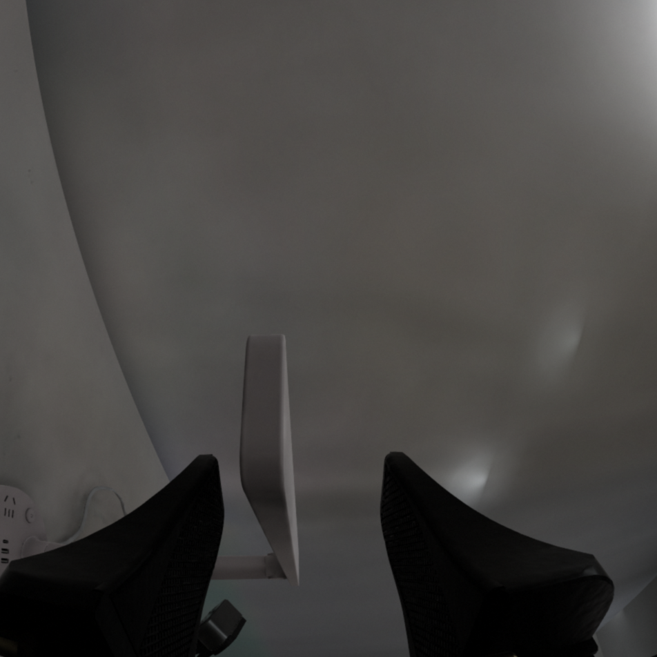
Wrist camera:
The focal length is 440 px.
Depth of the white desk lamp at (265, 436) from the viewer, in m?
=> approx. 0.079 m
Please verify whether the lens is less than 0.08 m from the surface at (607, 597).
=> yes
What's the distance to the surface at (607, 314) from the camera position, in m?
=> approx. 0.761 m
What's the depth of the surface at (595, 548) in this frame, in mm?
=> approx. 1308 mm
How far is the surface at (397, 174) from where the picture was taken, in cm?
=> approx. 61.1 cm
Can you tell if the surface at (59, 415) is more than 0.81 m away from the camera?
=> no
